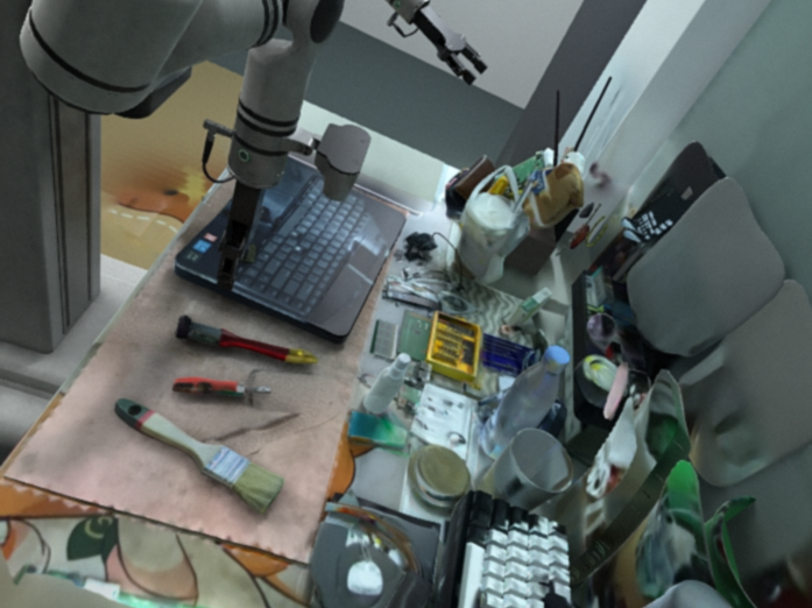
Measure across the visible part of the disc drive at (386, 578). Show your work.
Physical size ≈ 13.2 cm
Endpoints: (307, 565), (433, 587)
Size in pixels = √((433 - 307)² + (587 - 565)²) = 128 px
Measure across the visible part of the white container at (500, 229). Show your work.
Physical size ≈ 10.7 cm
Endpoints: (464, 208), (521, 241)
Size in pixels = √((521 - 464)² + (241 - 208)²) = 66 px
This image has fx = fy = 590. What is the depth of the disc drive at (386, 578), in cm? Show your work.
Distance = focal length × physical size / size in pixels = 590 × 13.2 / 128 = 60.8 cm
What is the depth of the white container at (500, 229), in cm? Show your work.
Distance = focal length × physical size / size in pixels = 590 × 10.7 / 66 = 95.7 cm
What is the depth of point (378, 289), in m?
0.925
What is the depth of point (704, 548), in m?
0.552
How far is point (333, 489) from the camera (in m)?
0.679
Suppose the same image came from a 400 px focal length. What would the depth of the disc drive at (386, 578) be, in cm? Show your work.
Distance = focal length × physical size / size in pixels = 400 × 13.2 / 128 = 41.2 cm
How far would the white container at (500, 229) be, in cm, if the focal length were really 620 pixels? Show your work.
Distance = focal length × physical size / size in pixels = 620 × 10.7 / 66 = 100.5 cm
